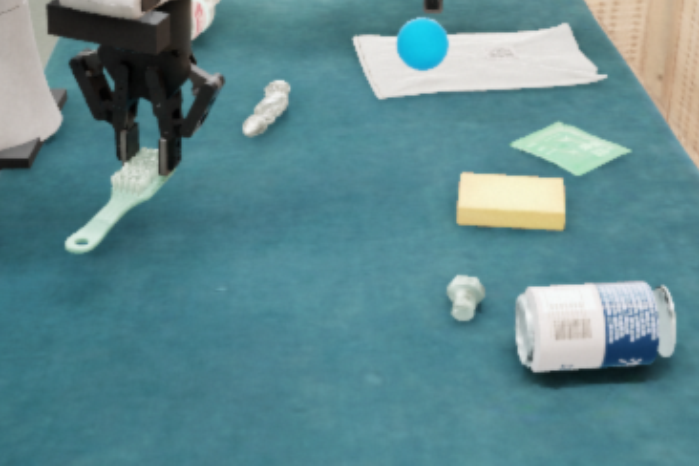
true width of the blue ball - 6.3 cm
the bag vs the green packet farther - The bag
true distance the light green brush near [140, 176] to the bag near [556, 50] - 62.1 cm
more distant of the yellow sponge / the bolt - The yellow sponge
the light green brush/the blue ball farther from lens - The blue ball
